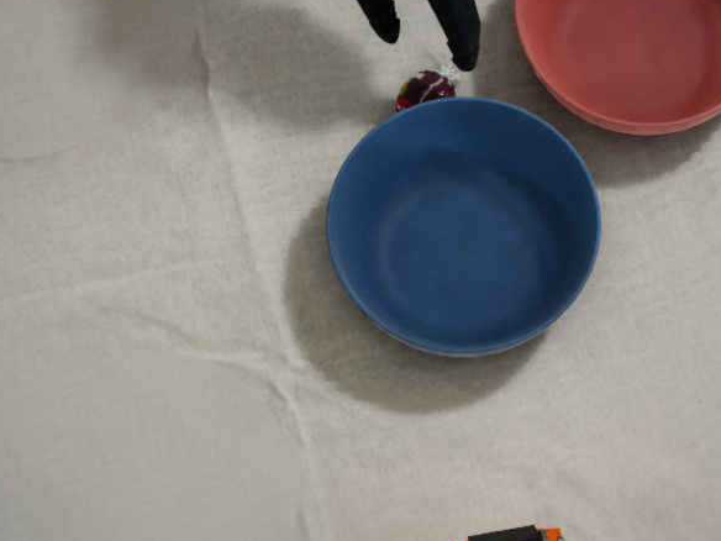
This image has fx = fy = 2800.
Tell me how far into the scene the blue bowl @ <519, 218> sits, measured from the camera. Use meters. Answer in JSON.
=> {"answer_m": 1.34}
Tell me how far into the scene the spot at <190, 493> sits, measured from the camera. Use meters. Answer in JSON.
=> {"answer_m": 1.30}
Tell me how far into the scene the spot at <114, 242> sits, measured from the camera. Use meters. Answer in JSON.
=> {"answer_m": 1.35}
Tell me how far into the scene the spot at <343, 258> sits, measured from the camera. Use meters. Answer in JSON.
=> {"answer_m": 1.31}
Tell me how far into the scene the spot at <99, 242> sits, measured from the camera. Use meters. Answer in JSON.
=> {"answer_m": 1.35}
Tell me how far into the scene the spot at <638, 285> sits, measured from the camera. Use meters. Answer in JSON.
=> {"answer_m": 1.33}
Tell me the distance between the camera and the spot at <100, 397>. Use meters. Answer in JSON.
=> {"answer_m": 1.32}
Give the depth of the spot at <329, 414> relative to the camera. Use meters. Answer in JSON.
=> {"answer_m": 1.31}
